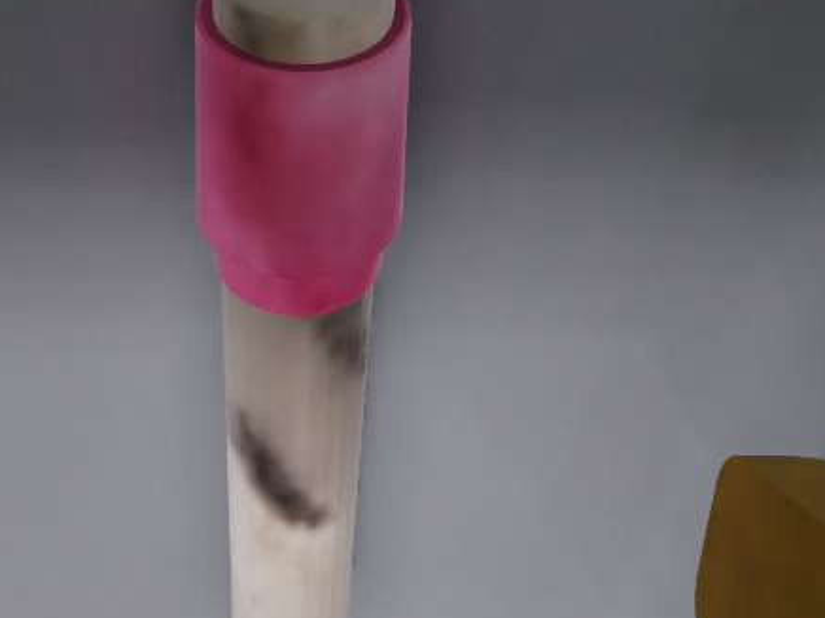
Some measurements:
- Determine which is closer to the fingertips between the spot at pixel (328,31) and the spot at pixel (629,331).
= spot at pixel (328,31)
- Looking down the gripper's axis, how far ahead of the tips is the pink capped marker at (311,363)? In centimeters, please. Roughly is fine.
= 4
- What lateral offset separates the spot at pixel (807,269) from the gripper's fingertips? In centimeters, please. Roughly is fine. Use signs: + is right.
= +5
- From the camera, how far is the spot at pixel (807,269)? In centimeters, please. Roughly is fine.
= 13
